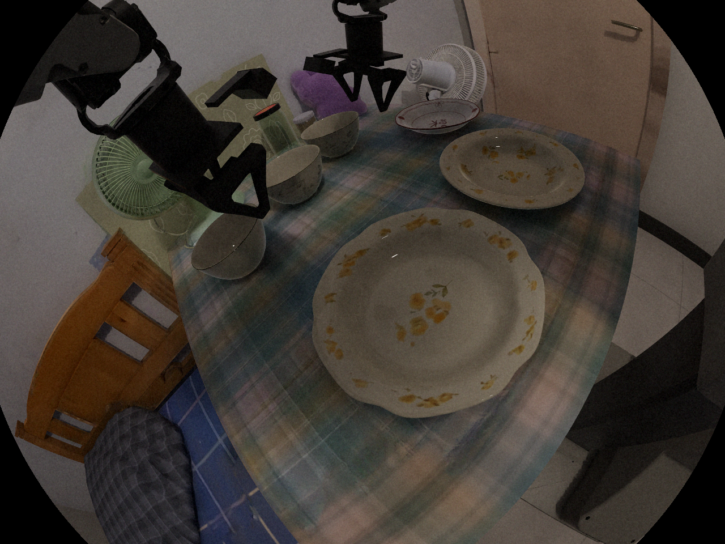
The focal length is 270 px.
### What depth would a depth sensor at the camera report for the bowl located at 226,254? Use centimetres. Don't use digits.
forty-one centimetres

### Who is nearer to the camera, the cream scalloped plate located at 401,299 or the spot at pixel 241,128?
the spot at pixel 241,128

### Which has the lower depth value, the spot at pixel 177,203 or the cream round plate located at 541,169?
the cream round plate located at 541,169

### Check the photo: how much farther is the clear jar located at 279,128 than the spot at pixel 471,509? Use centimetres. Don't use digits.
forty-three centimetres

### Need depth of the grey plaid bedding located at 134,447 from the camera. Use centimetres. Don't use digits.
forty-five centimetres

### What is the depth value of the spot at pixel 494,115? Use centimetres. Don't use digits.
forty-seven centimetres

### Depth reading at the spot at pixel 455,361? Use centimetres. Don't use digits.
twenty-one centimetres

